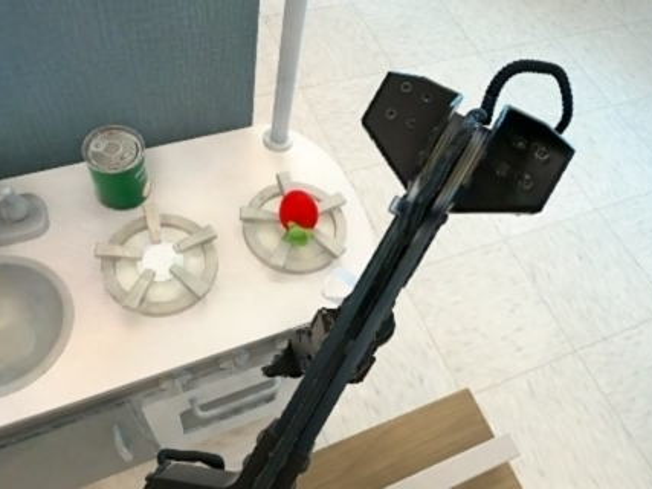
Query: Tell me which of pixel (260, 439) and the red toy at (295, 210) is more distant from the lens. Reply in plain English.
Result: the red toy at (295, 210)
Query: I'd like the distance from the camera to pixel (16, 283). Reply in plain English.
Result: It's roughly 24.7 in from the lens.
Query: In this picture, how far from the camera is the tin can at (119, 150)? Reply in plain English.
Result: Approximately 24.2 in.
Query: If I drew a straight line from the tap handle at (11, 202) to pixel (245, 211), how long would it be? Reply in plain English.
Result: I'd say 10.2 in.
